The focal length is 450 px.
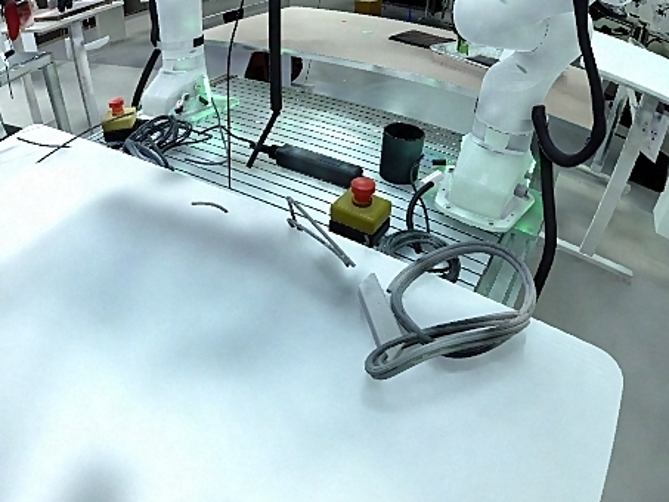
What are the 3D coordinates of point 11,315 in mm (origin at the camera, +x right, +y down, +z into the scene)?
(-391, 68, 442)

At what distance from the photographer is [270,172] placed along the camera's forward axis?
886 mm

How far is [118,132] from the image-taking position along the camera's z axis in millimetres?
979

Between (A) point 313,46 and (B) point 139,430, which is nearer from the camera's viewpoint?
(B) point 139,430

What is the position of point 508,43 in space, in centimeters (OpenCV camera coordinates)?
(26.5, -32.5, 61.2)

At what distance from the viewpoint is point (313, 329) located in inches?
17.61

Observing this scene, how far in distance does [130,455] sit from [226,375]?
0.12 metres

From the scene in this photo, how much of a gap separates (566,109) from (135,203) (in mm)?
890

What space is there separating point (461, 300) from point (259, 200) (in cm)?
45.0

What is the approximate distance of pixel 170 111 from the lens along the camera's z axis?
1.04 m

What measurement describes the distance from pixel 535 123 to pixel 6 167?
97.9 cm

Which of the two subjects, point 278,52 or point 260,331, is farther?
point 278,52

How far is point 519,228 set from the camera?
0.76 metres

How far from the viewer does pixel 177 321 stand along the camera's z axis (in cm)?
44.9

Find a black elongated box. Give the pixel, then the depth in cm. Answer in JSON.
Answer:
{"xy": [328, 167], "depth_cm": 83.5}

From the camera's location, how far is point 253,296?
0.48m

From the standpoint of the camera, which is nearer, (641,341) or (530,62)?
(530,62)

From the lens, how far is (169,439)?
346mm

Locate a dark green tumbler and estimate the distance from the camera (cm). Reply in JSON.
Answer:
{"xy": [405, 136], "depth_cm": 87.4}
